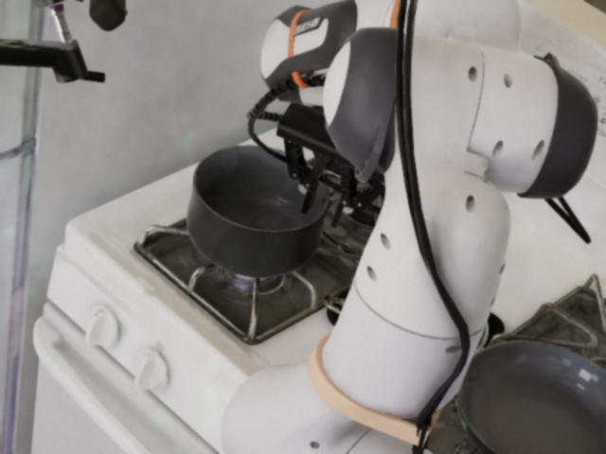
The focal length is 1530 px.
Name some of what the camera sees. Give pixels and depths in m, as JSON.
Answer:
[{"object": "grate", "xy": [542, 311], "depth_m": 1.913}, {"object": "stove knob", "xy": [148, 376], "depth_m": 1.828}]

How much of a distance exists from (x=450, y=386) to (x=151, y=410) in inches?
29.77

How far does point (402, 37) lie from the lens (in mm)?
1130

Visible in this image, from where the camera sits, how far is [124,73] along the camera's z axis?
73.89 inches

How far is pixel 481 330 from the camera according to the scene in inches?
46.94

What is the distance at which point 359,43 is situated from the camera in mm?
1174

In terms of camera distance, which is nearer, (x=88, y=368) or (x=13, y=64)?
(x=13, y=64)

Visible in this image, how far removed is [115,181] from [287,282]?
0.868ft

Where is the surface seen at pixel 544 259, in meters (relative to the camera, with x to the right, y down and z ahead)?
(0.320, 0.043, 2.027)

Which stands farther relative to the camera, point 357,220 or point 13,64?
point 357,220

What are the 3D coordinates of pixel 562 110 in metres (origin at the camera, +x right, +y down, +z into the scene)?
(0.200, -0.090, 1.178)

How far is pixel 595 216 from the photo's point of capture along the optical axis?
203.6 cm

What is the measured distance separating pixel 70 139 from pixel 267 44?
1.309 feet

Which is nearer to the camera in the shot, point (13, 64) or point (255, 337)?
point (13, 64)

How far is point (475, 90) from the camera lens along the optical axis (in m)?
1.164

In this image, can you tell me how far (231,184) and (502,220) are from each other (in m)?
0.825

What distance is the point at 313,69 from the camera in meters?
1.468

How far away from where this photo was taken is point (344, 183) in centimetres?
178.5
